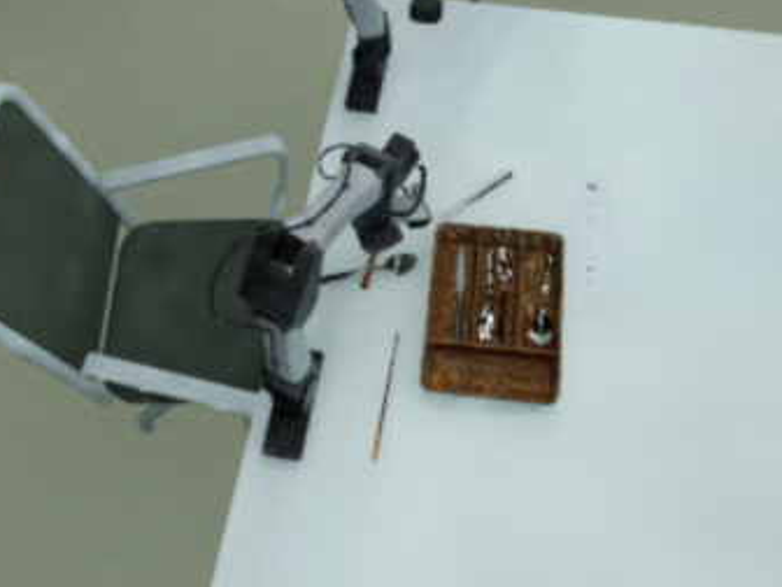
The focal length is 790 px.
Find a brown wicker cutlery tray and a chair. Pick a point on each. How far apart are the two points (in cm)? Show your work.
Brown wicker cutlery tray: at (524, 371), depth ≈ 141.9 cm
Chair: at (12, 285), depth ≈ 143.4 cm
Difference in the image plane ≈ 94.3 cm
Depth difference = 143.4 − 141.9 = 1.5 cm
Total distance = √(difference in the image plane² + depth difference²) = √(94.3² + 1.5²) = 94.3 cm
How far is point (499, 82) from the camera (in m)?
1.704
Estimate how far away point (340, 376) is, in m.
1.432
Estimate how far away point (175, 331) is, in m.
1.783
